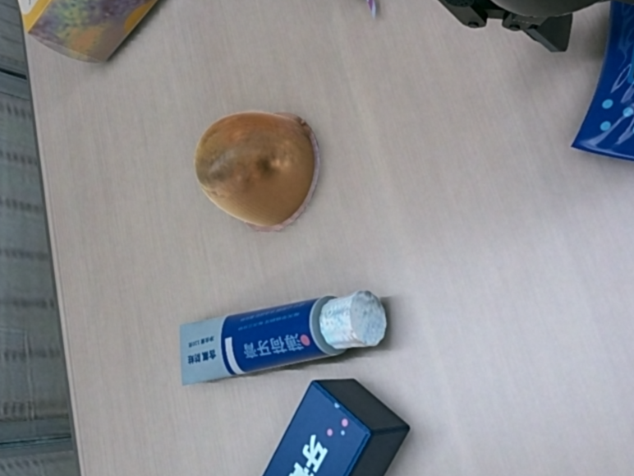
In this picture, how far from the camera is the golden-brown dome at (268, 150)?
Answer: 456 millimetres
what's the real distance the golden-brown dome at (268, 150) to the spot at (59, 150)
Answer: 306 millimetres
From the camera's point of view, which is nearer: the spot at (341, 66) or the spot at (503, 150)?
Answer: the spot at (503, 150)
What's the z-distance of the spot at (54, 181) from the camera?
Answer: 681 millimetres
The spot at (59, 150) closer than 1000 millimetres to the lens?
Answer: yep
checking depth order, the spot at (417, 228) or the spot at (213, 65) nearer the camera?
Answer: the spot at (417, 228)
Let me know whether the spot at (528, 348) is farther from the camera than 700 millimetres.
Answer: nope
